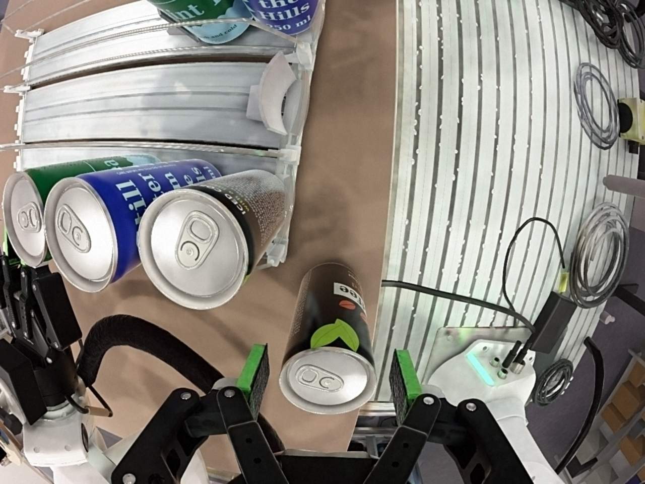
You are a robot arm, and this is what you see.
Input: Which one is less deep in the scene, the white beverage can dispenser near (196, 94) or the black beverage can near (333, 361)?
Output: Pretty sure it's the black beverage can.
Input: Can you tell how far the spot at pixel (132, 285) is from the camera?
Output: Roughly 10.3 in.
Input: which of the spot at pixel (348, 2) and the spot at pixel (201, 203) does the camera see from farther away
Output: The spot at pixel (348, 2) is farther.
